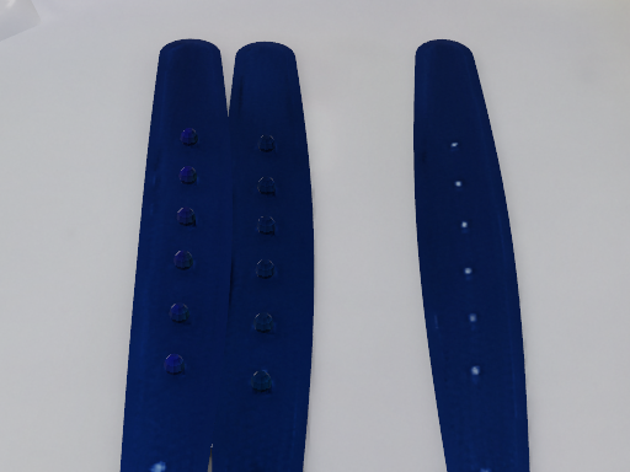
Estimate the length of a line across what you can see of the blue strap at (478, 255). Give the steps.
Real span: about 4.8 cm
Opposite edges: (418, 262), (514, 252)
Apparent span = sqrt((514 - 418)^2 + (262 - 252)^2) = 97 px
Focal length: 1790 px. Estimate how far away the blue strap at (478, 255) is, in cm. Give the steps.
Depth = focal length * real span / apparent span = 1790 * 4.8 / 97 = 88.6 cm
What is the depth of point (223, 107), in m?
0.97
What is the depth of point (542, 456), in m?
0.75
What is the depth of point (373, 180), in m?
0.92
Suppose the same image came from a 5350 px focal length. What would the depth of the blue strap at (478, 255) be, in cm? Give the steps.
Depth = focal length * real span / apparent span = 5350 * 4.8 / 97 = 264.7 cm
